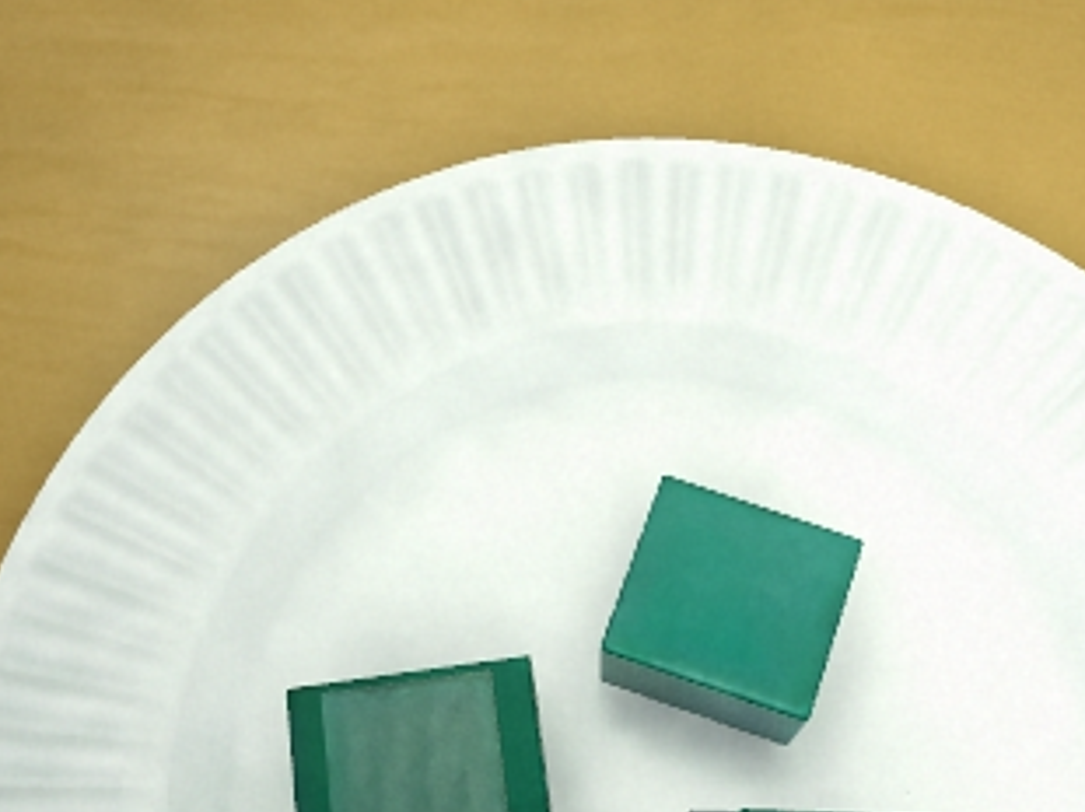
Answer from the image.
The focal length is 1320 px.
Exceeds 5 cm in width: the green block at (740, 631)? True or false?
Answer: false
